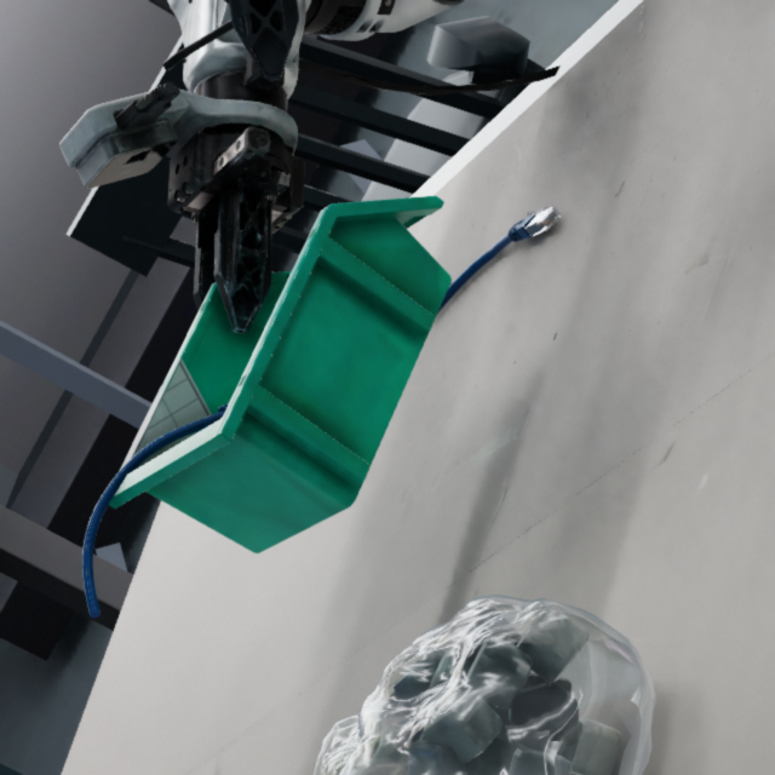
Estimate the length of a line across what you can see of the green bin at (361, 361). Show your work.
Actual span ~ 17.6 cm
Edges: (216, 531), (370, 201)
Apparent span = sqrt((370 - 216)**2 + (531 - 201)**2) = 364 px
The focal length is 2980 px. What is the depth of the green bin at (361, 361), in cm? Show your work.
Distance = focal length * actual span / apparent span = 2980 * 17.6 / 364 = 144.1 cm
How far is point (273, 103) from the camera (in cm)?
153.0
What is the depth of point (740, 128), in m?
1.39
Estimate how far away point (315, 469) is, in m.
1.37
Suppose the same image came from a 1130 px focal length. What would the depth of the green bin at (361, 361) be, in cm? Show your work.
Distance = focal length * actual span / apparent span = 1130 * 17.6 / 364 = 54.6 cm
